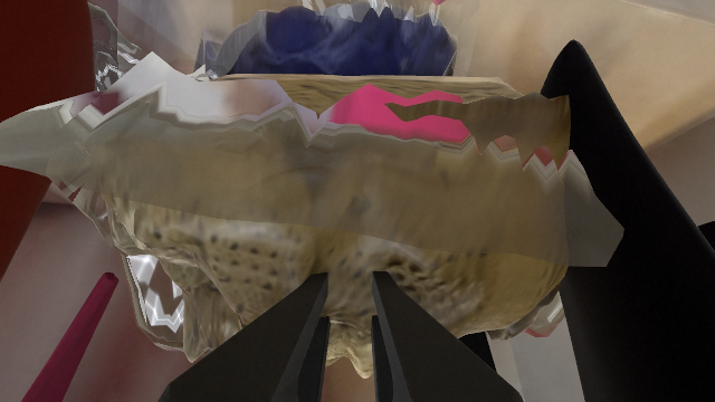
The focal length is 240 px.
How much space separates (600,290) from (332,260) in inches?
3.45

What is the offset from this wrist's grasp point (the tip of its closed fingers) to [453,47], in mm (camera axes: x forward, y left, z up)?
(37, -63, 128)

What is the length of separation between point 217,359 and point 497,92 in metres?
0.136

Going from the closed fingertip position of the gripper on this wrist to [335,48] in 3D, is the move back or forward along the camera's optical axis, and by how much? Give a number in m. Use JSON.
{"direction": "forward", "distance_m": 0.035}

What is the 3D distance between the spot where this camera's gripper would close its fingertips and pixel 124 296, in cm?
54.5

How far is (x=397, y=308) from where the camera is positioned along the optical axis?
67 mm

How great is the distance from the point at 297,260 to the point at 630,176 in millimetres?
100

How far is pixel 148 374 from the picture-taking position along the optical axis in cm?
39.1

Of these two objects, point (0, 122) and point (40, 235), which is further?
point (40, 235)

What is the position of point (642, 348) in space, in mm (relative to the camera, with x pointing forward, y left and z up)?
(62, -73, -38)

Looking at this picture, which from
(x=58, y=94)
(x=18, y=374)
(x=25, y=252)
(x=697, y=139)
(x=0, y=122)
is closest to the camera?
(x=0, y=122)

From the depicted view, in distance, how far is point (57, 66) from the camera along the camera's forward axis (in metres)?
0.093

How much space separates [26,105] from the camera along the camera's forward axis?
0.084 metres

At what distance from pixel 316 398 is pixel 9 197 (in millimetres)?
128

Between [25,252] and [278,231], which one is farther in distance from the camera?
[25,252]

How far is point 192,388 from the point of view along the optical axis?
41mm

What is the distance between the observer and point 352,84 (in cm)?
11.5

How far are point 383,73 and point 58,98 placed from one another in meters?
0.152

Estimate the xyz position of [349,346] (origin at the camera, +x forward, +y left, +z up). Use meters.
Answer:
(0.108, 0.004, -0.065)

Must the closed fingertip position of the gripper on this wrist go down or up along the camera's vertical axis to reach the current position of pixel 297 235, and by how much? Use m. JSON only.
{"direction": "up", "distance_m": 0.020}

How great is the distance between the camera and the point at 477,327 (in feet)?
0.325

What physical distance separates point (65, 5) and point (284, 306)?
0.137 metres

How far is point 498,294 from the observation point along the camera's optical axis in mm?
91

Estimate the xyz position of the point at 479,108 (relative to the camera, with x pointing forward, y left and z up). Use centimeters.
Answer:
(8.3, -4.2, 3.2)

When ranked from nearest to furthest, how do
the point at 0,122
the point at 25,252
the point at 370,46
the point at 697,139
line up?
the point at 0,122 → the point at 370,46 → the point at 697,139 → the point at 25,252

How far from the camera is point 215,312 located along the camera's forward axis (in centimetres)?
11.2
